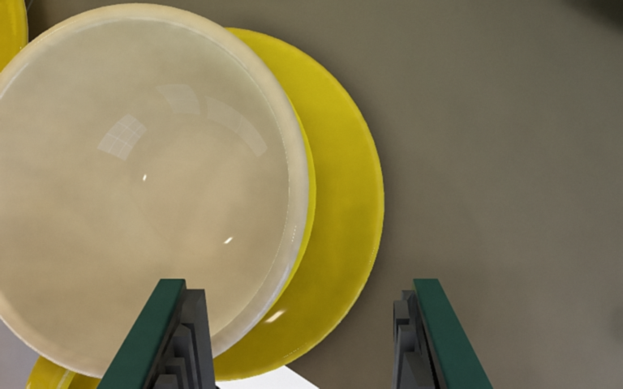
1. How far off is the point at (169,128) from whoever took this picture?
168 mm
2. How far off is the point at (113,292) from whoever took this picture?
152 mm
3. How far off is the point at (292,254) from whoever took this picture?
109 mm
